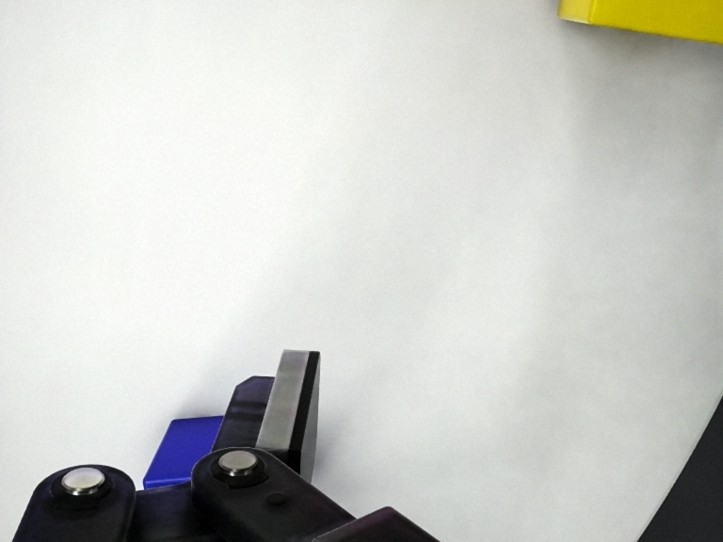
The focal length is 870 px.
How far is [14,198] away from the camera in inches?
13.90

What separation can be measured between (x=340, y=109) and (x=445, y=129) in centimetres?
4.2

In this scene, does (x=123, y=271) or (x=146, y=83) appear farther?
(x=123, y=271)

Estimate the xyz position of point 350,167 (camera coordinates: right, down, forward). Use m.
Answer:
(-0.004, -0.041, 0.347)

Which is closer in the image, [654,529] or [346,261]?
[346,261]

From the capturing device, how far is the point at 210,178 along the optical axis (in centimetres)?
34.9

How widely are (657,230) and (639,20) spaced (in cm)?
10.2

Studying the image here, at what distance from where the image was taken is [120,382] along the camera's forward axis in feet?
1.24

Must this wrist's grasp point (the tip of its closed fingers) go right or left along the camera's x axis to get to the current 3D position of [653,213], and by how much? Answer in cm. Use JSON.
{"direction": "right", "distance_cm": 8.3}

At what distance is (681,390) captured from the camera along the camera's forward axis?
1.233 feet

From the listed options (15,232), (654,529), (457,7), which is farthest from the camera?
(654,529)

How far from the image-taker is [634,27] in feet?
0.92

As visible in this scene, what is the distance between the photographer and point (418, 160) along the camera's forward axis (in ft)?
1.13

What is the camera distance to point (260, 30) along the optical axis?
13.02 inches

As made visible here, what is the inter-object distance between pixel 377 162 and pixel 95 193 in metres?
0.12

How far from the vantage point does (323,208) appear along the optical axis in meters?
0.35

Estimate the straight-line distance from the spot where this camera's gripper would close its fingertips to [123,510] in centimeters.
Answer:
9.4

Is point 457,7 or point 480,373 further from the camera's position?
point 480,373

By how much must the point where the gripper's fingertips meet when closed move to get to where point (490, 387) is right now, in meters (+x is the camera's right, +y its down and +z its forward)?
(0.021, 0.029, 0.206)

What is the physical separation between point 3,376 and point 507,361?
0.22m

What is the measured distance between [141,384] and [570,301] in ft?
0.62

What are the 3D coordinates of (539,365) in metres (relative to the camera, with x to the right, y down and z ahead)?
(0.077, 0.041, 0.373)

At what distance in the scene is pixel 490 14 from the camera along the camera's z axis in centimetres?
32.8

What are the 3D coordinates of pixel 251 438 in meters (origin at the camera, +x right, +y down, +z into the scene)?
(-0.016, 0.025, 0.130)

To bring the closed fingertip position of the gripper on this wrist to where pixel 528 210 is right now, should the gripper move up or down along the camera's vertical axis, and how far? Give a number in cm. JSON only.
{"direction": "up", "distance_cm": 4.6}

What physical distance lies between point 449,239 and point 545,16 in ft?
0.31

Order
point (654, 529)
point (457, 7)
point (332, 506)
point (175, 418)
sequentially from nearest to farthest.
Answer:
point (332, 506)
point (457, 7)
point (175, 418)
point (654, 529)
